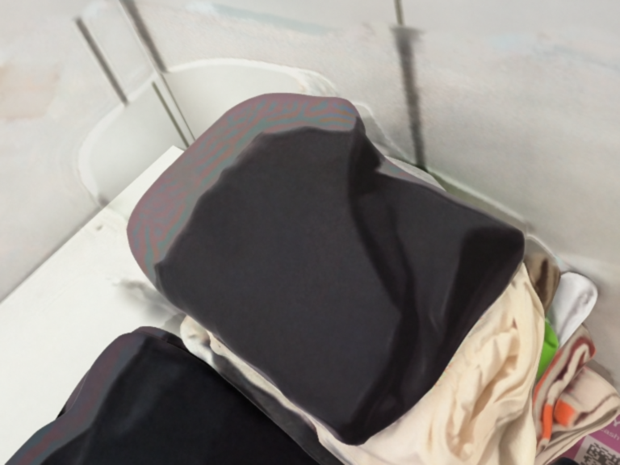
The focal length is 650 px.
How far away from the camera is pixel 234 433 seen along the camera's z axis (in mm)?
414

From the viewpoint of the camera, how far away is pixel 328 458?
37.0 cm

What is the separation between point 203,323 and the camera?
0.371 metres

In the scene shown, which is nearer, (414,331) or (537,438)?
(414,331)

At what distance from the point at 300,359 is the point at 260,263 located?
0.060 metres

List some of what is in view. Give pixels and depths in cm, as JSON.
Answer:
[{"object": "charcoal folded garment", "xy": [383, 270], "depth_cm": 33.1}]

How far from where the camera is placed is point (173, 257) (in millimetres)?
373

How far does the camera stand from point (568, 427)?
0.423 metres

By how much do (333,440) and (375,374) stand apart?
0.193ft

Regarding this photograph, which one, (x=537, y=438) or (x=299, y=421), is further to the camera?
(x=537, y=438)

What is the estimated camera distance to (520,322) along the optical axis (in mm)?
344

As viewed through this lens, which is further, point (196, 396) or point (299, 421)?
point (196, 396)

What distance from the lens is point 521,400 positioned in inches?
13.55

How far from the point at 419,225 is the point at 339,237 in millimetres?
43

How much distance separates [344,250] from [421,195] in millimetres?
53

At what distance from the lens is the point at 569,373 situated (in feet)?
1.399

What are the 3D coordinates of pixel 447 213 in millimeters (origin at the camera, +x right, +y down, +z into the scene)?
(74, -10, 346)

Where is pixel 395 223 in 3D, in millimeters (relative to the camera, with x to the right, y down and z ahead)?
(46, -5, 344)
